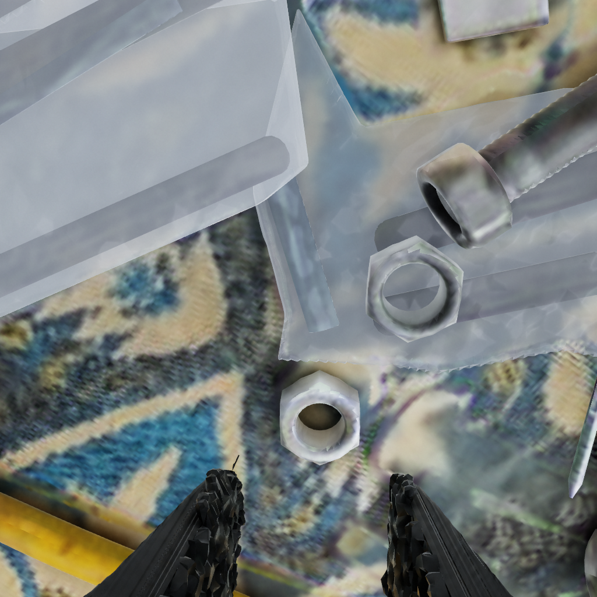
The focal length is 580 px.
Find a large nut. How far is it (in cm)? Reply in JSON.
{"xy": [411, 324], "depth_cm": 10.0}
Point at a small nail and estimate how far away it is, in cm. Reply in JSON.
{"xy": [583, 443], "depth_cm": 10.8}
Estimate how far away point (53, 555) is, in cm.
12.0
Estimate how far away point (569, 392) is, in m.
0.12
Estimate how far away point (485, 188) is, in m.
0.09
